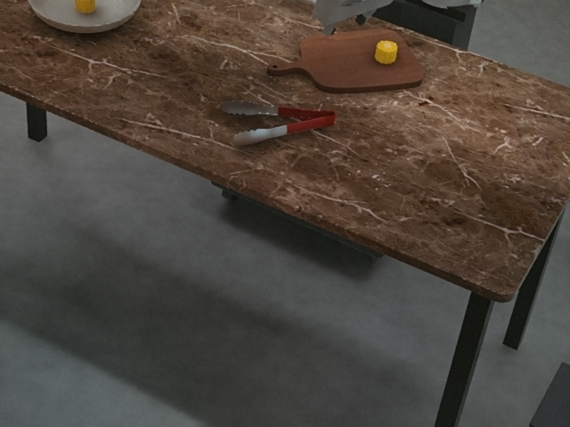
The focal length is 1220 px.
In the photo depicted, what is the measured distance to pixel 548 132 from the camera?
8.397ft

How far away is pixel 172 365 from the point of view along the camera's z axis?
2.954 m

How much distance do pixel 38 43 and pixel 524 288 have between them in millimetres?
1289

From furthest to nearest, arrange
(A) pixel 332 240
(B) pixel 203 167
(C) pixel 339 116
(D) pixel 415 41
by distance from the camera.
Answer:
(A) pixel 332 240 → (D) pixel 415 41 → (C) pixel 339 116 → (B) pixel 203 167

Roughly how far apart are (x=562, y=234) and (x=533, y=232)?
1.190m

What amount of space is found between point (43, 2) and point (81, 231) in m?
0.756

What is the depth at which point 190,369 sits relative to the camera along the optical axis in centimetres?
294.9

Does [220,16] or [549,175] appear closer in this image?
[549,175]

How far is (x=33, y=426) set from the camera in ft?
9.110

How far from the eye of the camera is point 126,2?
2762 millimetres

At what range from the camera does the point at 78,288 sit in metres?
3.118

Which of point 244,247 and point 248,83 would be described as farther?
point 244,247

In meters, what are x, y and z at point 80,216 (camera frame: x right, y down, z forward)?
(-0.557, 0.008, 3.323)

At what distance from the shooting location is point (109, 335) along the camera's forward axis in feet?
9.863

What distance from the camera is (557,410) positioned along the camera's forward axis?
2946 mm

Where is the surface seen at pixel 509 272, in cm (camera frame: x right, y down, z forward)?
(40.9, 10.8, 222.1)

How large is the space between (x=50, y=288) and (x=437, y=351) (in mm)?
995

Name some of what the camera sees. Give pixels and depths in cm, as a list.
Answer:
- brown cutting board (347,75): 261.7 cm
